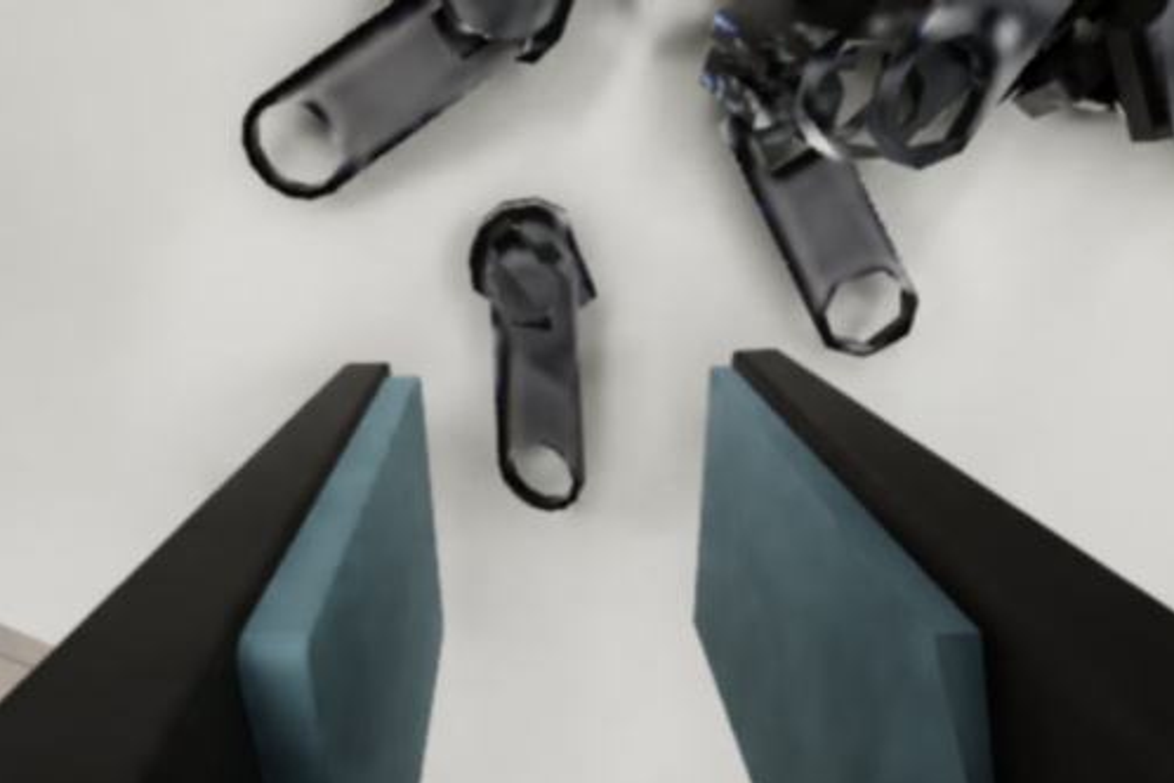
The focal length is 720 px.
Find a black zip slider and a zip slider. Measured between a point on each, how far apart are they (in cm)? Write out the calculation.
Black zip slider: at (343, 81), depth ≈ 6.6 cm
Zip slider: at (536, 329), depth ≈ 7.3 cm
Difference across the image ≈ 2.8 cm
Depth difference = 7.3 - 6.6 = 0.7 cm
Straight-line distance = √(difference across the image² + depth difference²) = √(2.8² + 0.7²) = 2.9 cm
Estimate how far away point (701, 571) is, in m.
0.07
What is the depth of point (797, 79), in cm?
6.3
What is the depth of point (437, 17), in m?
0.06
